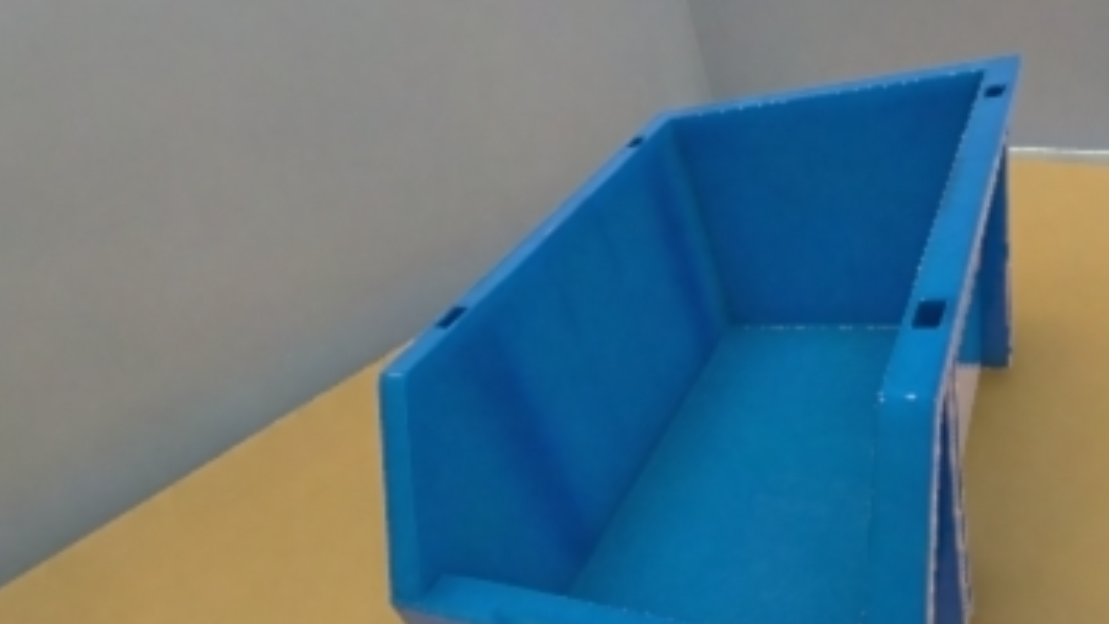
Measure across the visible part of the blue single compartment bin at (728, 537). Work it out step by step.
True size ≈ 15.4 cm
Edges: (404, 349), (967, 434)
Size in the image = √((967 - 404)² + (434 - 349)²) = 569 px
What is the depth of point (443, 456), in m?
0.224
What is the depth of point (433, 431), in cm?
22.0
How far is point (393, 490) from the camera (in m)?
0.218
